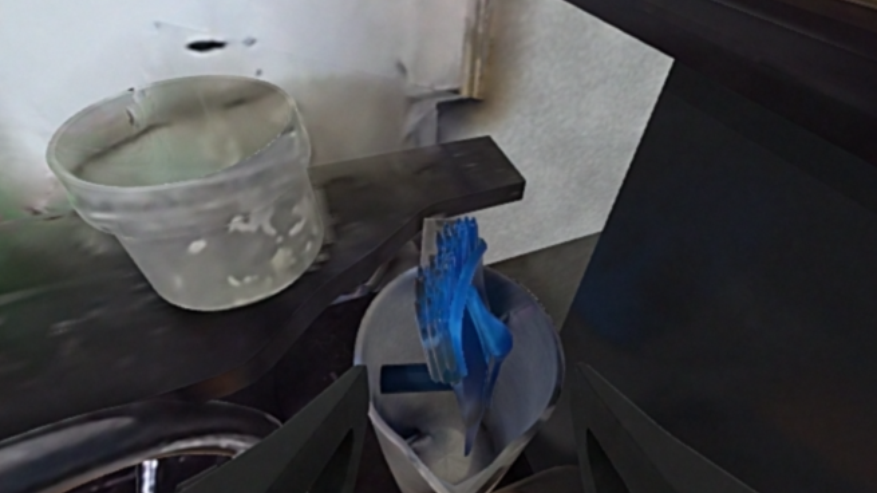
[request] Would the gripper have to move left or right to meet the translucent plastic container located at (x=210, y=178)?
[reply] left
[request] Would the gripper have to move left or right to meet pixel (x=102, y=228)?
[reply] left
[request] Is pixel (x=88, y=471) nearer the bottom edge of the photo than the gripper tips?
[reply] yes
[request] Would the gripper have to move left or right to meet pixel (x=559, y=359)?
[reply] right
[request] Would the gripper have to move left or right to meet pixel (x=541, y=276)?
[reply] right
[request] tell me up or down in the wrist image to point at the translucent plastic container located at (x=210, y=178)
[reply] up
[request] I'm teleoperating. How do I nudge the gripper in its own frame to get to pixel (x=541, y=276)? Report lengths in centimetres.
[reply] 8.9 right, then 18.5 down, then 37.1 forward
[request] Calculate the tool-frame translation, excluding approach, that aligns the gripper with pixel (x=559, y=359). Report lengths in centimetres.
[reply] 3.9 right, then 4.4 down
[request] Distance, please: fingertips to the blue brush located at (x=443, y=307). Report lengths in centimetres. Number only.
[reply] 2.1
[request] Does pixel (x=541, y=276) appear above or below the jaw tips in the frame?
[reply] above
